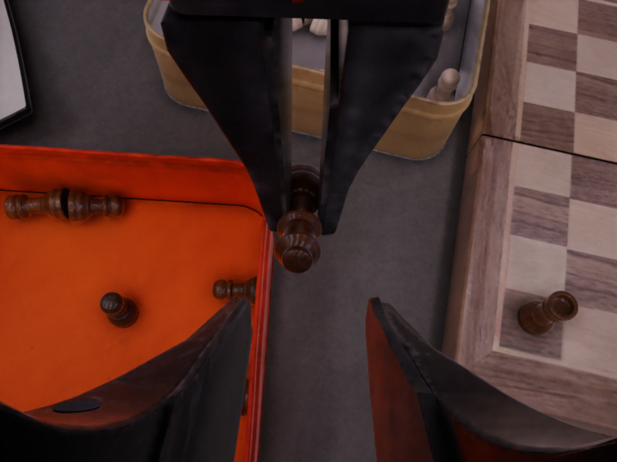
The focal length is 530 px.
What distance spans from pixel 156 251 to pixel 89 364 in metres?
0.067

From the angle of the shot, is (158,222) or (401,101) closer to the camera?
(401,101)

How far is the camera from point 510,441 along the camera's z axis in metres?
0.057

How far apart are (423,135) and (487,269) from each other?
0.272 feet

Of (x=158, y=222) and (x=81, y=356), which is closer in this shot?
(x=81, y=356)

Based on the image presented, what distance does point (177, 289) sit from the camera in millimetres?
288

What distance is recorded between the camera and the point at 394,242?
0.308 metres

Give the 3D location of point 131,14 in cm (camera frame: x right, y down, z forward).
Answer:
(-11.9, -14.5, 35.7)

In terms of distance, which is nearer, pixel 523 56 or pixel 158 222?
pixel 158 222

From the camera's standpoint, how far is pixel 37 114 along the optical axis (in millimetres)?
326

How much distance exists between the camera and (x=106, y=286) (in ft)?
0.939

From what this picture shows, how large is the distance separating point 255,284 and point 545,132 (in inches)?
7.38

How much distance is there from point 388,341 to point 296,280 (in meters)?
0.187

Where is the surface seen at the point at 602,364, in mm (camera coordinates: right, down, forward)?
(145, 66, 263)

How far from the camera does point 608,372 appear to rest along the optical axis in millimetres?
261

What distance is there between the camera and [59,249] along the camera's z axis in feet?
0.958

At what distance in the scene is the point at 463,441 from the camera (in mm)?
69
